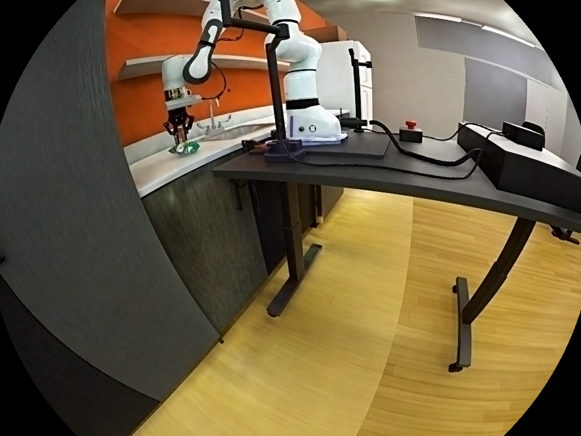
What's the distance from my viewpoint to the green chip packet at x=188, y=146? Reply in plain English.
The green chip packet at x=188, y=146 sits about 729 millimetres away.

Guess how far the surface at x=257, y=140 is from the lens. Reply in plain English.
It's 867 millimetres away.

For this image, is the surface at x=390, y=180 less than 700 millimetres away from the camera? (yes/no)
Yes.

Depth of the surface at x=424, y=216 minus depth of the surface at x=266, y=269? Reply in plain English.
About 559 millimetres.

What's the depth to the surface at x=201, y=110? Reply in plain English.
Roughly 1197 millimetres from the viewpoint.

